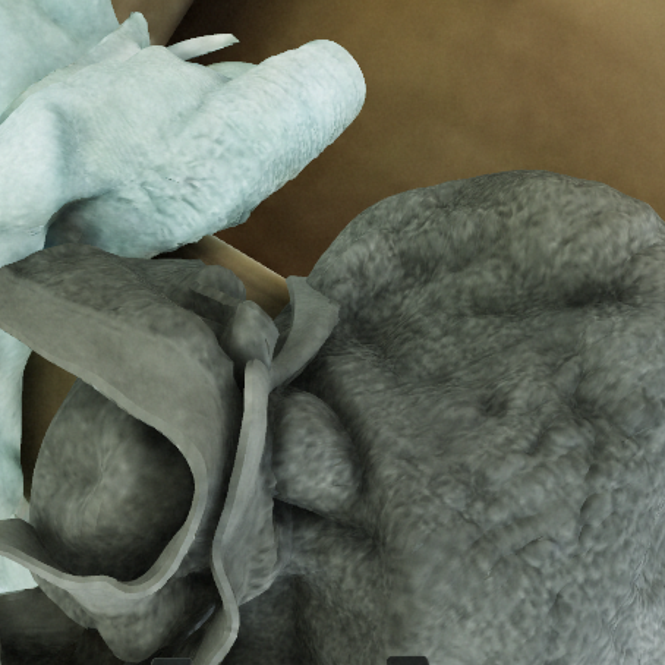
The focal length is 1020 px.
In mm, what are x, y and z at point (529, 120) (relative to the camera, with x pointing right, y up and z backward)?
(105, 113, -549)

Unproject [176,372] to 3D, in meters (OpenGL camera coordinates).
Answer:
(-0.034, -0.009, -0.222)

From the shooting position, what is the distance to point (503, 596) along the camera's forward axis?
218mm

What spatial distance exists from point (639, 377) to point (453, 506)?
58 millimetres

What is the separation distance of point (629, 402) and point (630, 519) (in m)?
0.027

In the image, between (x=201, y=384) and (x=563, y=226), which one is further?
(x=563, y=226)

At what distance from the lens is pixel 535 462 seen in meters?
0.230

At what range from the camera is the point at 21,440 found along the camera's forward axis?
31.2 centimetres

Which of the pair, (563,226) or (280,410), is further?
(563,226)

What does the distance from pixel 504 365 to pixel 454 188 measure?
7.9 cm

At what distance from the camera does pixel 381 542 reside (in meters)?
0.231

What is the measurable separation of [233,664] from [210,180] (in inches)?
5.19

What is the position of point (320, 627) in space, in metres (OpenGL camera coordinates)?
(-0.003, -0.071, -0.248)

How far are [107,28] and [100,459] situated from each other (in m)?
0.179

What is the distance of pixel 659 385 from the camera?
0.245m

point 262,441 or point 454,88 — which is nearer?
point 262,441

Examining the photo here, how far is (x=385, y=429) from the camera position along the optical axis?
0.237 metres

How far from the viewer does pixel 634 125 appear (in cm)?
54.6

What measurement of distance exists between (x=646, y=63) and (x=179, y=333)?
15.80 inches

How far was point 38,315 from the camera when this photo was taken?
24.0 cm

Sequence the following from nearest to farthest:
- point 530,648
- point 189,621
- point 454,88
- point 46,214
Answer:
point 530,648
point 189,621
point 46,214
point 454,88

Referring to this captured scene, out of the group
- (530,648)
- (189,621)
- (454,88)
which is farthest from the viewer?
(454,88)

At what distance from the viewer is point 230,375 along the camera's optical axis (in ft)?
0.751
